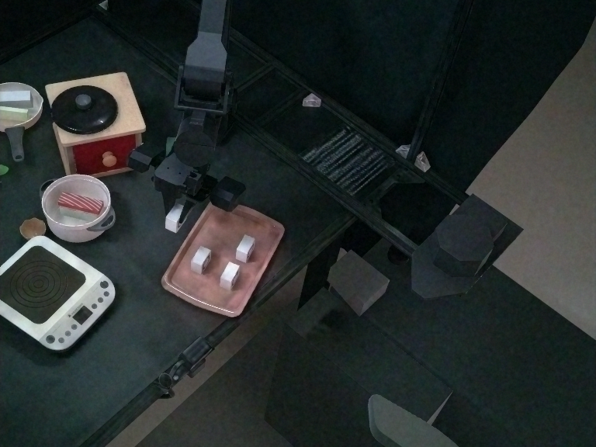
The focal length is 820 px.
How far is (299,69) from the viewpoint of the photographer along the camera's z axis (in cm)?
182.9

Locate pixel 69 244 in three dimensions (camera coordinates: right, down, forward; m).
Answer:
(-0.395, 0.037, 1.420)

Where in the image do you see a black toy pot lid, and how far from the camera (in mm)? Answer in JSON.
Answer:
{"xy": [85, 100], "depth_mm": 1434}

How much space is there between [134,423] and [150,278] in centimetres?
76.4

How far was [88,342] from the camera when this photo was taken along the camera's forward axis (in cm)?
131.6

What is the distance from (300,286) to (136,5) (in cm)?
91.4

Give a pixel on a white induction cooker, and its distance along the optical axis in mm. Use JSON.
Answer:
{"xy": [46, 301], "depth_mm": 1313}

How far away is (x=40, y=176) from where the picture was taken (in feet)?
4.92

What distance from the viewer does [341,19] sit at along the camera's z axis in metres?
1.61

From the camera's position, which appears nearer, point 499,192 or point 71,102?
point 71,102

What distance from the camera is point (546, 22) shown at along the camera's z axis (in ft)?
4.36

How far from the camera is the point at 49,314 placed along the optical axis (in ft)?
4.26

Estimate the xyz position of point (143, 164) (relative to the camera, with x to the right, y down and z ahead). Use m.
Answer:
(-0.239, -0.092, 1.278)

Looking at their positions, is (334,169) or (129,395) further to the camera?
(334,169)

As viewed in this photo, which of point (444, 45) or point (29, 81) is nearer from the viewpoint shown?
point (444, 45)

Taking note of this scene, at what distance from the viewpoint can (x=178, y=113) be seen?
1631 millimetres

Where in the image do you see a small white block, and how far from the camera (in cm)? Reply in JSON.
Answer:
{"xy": [171, 225], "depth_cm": 133.4}

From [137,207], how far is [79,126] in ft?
0.58

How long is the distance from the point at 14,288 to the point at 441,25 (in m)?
0.83

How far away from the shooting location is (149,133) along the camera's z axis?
1592 millimetres
